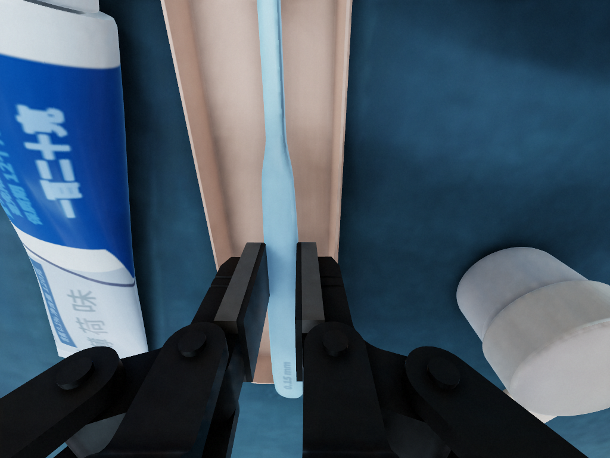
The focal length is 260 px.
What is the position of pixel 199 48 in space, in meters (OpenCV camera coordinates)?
(-0.034, -0.059, 0.085)

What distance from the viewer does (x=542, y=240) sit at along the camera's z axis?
0.401 ft

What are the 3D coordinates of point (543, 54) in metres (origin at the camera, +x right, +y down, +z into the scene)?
(0.081, -0.059, 0.088)

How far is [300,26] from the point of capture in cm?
8.3

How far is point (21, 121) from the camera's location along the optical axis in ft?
0.207

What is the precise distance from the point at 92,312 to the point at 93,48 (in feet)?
0.347

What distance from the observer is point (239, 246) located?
12.0 cm

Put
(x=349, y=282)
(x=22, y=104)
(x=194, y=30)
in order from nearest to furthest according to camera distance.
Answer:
(x=22, y=104)
(x=194, y=30)
(x=349, y=282)

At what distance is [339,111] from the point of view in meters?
0.081

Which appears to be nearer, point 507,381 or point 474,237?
point 507,381

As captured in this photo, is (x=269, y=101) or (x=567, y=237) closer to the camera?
(x=269, y=101)

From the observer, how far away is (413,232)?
12.0 cm

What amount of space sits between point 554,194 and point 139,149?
6.77 inches

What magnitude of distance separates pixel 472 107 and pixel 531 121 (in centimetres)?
2.4

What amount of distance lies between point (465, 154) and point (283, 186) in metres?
0.077

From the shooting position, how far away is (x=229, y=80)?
8.9cm

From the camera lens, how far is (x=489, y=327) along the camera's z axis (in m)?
0.105
